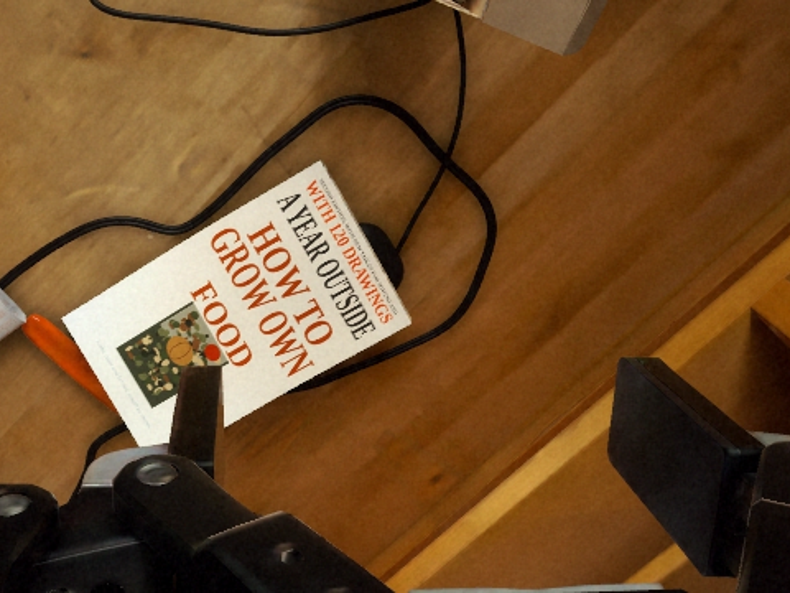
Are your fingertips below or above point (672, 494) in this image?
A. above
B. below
A
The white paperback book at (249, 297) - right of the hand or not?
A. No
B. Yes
A
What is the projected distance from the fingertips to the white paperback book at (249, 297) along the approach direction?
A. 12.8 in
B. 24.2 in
A
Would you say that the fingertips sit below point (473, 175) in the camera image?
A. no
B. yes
B
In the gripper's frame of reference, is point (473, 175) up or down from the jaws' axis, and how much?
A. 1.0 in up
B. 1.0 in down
B
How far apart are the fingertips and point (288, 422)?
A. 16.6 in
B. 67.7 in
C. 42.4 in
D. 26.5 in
A
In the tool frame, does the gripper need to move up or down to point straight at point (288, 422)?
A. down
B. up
A
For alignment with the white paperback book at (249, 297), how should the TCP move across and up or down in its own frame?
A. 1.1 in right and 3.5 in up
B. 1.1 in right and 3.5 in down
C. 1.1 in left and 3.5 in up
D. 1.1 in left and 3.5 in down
D
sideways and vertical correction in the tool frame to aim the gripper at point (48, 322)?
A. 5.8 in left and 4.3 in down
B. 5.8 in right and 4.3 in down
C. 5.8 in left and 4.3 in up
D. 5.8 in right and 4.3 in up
A
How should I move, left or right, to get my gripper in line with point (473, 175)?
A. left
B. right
B
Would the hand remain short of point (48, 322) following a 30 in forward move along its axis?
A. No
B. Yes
A
